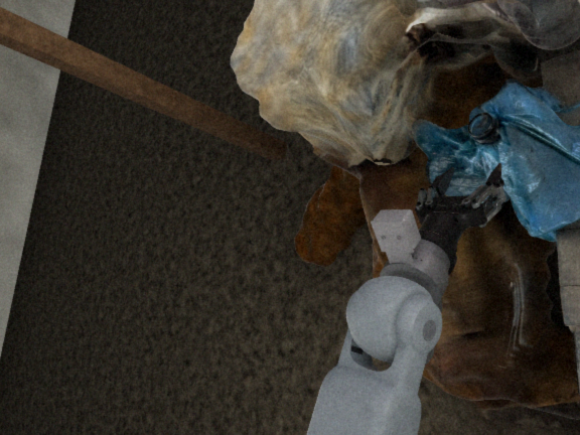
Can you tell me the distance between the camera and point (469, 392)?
4.023ft

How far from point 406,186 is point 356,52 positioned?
35.3 centimetres

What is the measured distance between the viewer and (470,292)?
1.06m

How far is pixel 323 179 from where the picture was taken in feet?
6.31

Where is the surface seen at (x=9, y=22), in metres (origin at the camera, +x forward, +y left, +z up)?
(1.325, 0.739, 0.513)

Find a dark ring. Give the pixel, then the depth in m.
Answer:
(476, 117), 0.830 m

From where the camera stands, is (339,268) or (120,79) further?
(339,268)

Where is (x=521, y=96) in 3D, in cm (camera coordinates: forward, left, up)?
(81.9, -36.6, 19.2)

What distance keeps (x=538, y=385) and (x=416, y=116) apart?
0.65 metres

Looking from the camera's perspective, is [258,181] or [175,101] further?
[258,181]

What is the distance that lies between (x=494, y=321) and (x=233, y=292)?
1268 mm

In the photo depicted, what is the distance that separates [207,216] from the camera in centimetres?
236.2

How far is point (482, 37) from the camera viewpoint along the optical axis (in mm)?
848

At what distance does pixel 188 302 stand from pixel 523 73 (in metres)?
1.79

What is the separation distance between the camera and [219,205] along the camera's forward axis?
232.4 cm

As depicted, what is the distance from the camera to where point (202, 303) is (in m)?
2.25

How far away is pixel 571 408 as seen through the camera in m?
1.12

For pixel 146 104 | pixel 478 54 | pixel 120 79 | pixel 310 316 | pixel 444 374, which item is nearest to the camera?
pixel 478 54
